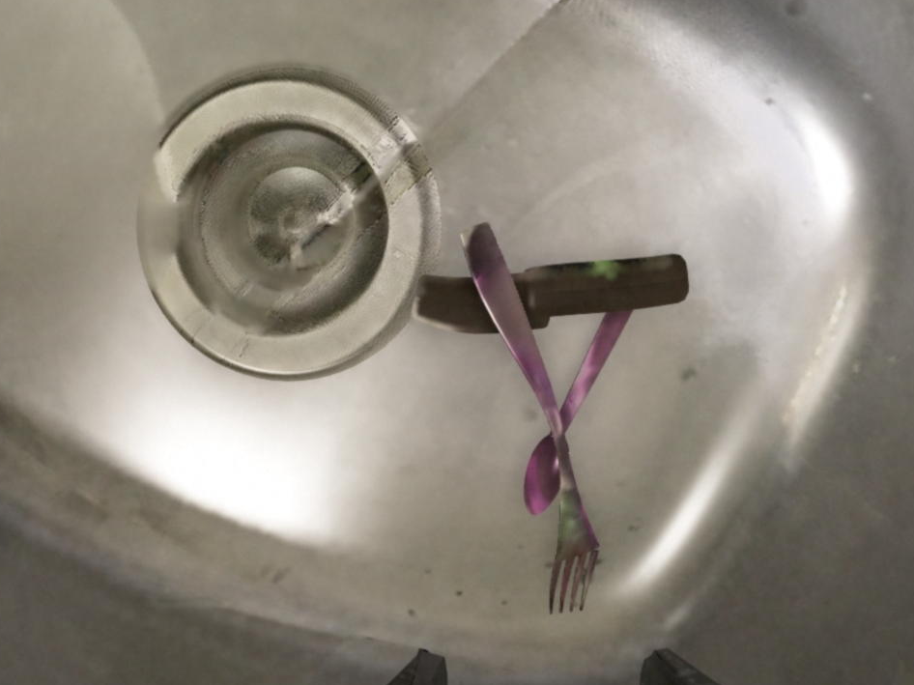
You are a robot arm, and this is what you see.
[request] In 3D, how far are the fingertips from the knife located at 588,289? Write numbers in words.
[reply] One hundred fifty-nine millimetres.
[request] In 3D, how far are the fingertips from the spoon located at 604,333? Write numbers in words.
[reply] One hundred sixty-six millimetres.
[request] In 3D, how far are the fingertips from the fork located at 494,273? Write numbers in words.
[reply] One hundred fifty-three millimetres.
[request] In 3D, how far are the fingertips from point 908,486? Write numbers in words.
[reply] One hundred eighty-four millimetres.
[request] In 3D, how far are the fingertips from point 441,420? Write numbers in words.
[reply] One hundred fifty-nine millimetres.
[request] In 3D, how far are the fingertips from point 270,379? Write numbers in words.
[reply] One hundred seventy-six millimetres.
